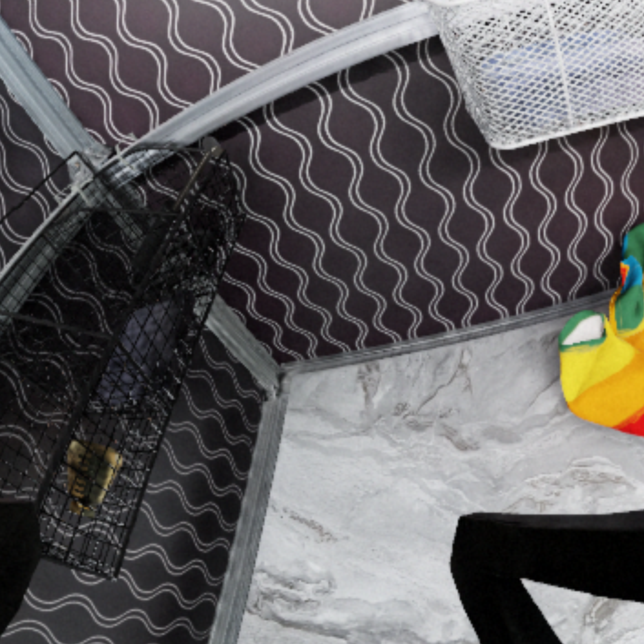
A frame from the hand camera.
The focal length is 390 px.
Please report the distance between the lens and the black wire basket at 48,477. Round it.
=> 5 inches
How far away from the viewer does the white mesh basket at 560,53 sit? Round it.
=> 6 inches
what's the real distance the white mesh basket at 560,53 to the black wire basket at 48,477
Round it.
=> 14 inches
how far is it pixel 615,489 to pixel 108,168
Round it.
=> 24 inches
Compute the depth of pixel 590,389 in camera coordinates. Round it.
=> 14 inches
